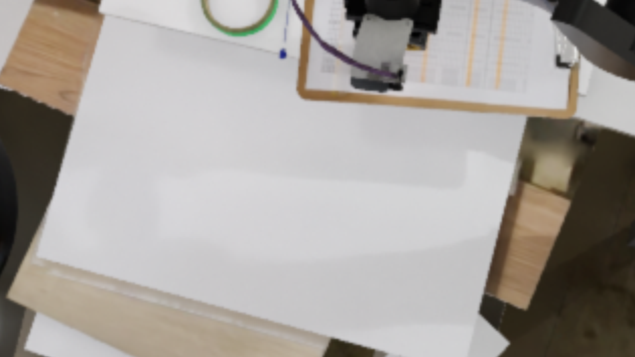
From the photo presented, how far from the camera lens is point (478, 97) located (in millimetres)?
1539

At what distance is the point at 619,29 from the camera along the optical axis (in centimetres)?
113.6

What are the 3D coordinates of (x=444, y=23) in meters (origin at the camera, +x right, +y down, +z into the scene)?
(0.146, -0.178, 1.552)

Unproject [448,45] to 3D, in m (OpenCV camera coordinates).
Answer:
(0.150, -0.153, 1.549)

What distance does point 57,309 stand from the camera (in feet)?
5.797

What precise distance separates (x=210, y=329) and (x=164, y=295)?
7.6 centimetres

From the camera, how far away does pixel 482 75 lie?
5.056ft

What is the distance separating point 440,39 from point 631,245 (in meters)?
1.069

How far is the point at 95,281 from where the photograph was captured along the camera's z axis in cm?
176.6

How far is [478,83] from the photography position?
1541mm

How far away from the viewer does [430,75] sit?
1548mm

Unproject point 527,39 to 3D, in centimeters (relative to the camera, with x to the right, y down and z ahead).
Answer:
(23.9, -15.9, 154.0)

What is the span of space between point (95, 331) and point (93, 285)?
6.0 cm

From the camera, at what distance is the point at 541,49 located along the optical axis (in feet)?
5.042

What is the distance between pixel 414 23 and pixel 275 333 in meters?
0.508

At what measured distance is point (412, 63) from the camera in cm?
155.2
